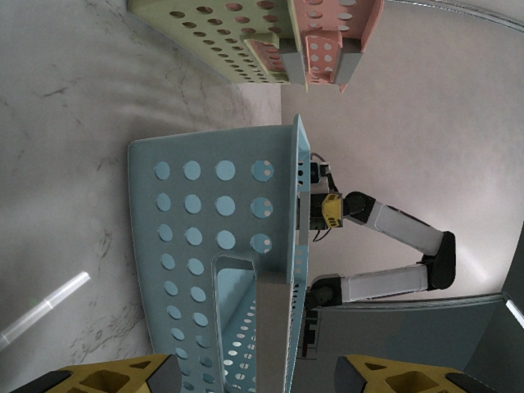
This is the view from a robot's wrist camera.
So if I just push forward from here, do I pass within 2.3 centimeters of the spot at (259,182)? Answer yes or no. No
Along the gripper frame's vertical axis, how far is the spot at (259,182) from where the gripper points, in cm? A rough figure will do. 6 up
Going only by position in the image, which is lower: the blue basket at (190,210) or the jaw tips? The jaw tips
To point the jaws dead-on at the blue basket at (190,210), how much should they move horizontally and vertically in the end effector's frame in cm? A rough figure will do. 5 left, 2 up
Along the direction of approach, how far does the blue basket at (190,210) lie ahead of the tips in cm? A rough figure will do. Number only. 12
